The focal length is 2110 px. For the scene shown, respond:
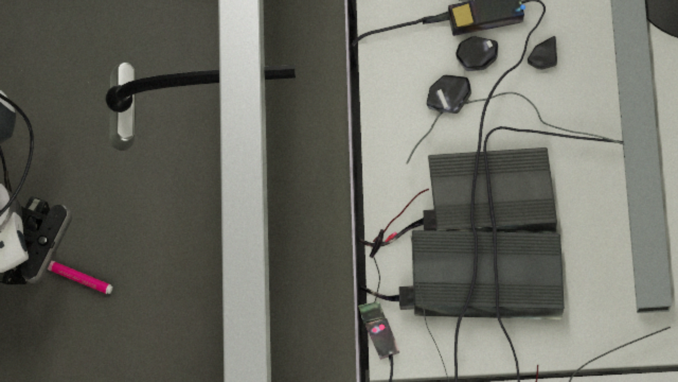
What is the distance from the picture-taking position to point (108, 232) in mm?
3219

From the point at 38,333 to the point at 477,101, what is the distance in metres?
0.755

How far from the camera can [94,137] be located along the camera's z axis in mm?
3264

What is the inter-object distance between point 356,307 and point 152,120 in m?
0.436

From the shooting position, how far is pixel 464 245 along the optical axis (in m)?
3.120

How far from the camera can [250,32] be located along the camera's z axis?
6.681 feet

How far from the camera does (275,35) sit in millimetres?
3289

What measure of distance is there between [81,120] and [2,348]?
1.227 feet

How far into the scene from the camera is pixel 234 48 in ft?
6.670

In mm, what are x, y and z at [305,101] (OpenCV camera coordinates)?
(-51, -138, 3255)

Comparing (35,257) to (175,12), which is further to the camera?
(175,12)

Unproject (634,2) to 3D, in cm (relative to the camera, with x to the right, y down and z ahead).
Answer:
(45.1, -28.7, 322.6)

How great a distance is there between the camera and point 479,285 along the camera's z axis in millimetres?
3102

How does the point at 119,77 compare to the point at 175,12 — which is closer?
the point at 119,77

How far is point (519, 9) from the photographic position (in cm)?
324.8

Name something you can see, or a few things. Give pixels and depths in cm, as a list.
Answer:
- power supply (529, 191): 313.6 cm
- pink marker (56, 268): 319.4 cm

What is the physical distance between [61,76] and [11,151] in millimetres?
141

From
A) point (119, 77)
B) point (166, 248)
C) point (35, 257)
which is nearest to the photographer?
point (119, 77)
